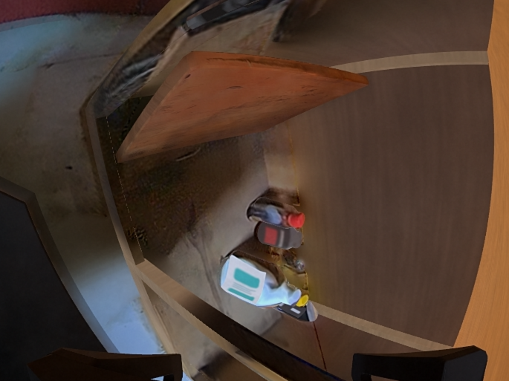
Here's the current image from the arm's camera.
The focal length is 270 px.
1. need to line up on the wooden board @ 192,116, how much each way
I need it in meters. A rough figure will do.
Shift 0.10 meters to the left and 0.24 meters up.
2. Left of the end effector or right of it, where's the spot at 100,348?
Looks like left.
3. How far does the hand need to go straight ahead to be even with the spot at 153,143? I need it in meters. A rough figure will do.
Approximately 0.28 meters.
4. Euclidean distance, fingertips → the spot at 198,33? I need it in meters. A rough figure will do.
Something like 0.22 meters.
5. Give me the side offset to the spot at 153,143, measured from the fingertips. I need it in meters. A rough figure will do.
About 0.19 meters to the left, I think.
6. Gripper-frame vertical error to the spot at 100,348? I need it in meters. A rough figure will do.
The TCP, moving up or down in the tool frame to center on the spot at 100,348, needs to go 0.11 meters down.
